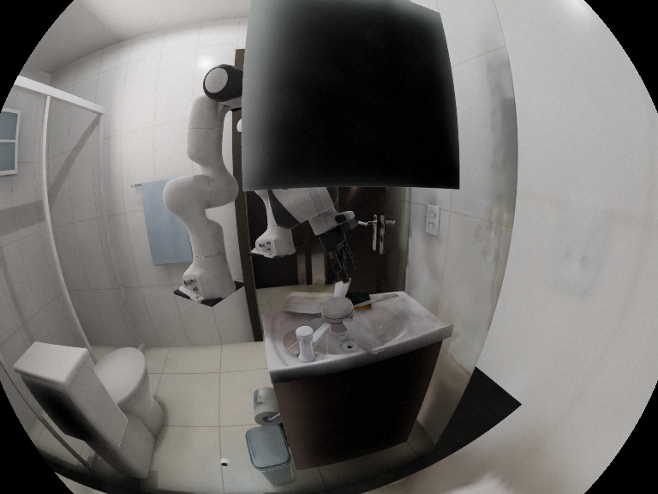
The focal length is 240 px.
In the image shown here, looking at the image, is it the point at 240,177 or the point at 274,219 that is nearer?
the point at 274,219

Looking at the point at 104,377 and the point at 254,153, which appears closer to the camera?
the point at 254,153

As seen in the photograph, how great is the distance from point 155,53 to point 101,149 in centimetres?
76.5

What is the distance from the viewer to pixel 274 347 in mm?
586

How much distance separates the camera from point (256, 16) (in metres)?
0.29

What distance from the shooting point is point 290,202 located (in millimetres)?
593

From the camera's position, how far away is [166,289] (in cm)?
149.2

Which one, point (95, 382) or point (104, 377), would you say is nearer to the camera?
point (95, 382)

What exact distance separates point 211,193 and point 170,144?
1043 mm

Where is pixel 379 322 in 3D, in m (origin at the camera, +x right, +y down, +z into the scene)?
(0.167, 0.246, 0.765)

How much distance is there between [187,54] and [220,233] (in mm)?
1451

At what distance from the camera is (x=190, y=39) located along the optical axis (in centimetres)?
105.4

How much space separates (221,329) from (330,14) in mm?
1935

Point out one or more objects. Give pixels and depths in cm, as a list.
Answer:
- mirror cabinet (330, 112): 37.2 cm
- grey-blue bin (264, 444): 72.5 cm

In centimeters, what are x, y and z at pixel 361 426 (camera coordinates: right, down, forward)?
(11.2, 60.9, 67.0)

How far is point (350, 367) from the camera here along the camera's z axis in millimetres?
533

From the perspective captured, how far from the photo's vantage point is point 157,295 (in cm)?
148.0

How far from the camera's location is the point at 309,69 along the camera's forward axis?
344mm
